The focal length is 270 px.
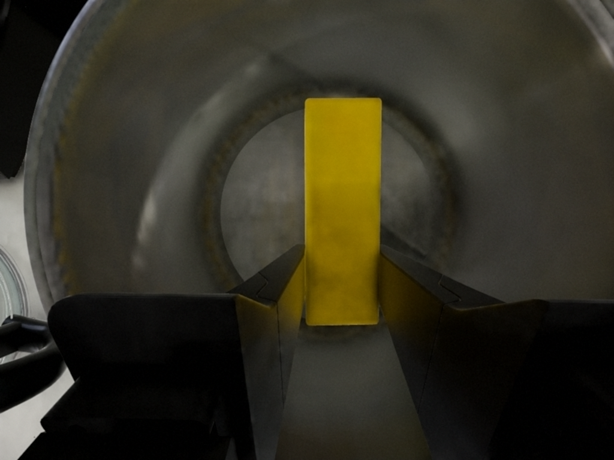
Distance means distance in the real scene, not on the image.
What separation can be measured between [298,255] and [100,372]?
6.0cm

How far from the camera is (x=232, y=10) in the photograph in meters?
0.104

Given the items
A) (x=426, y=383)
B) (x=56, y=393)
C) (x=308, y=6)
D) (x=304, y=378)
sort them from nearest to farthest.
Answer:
1. (x=426, y=383)
2. (x=308, y=6)
3. (x=304, y=378)
4. (x=56, y=393)

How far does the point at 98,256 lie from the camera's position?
0.097 m

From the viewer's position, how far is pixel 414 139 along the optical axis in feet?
0.552

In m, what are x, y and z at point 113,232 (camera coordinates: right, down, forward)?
(-0.076, 0.001, 0.105)

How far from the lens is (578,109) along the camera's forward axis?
0.091 meters

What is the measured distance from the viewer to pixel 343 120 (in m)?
0.094

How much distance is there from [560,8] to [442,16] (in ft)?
0.124

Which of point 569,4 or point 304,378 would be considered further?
point 304,378

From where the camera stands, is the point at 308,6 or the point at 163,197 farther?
the point at 163,197

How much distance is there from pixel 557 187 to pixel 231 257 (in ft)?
0.543

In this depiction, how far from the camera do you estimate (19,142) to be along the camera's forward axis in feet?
0.674

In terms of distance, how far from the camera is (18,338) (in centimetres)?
19.4

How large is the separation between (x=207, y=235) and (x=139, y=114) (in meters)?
0.080

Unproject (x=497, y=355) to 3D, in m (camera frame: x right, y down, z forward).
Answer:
(0.032, 0.021, 0.044)

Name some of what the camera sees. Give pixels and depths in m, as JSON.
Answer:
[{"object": "yellow block", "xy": [336, 226], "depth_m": 0.096}]

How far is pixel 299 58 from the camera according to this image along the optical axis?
0.462ft
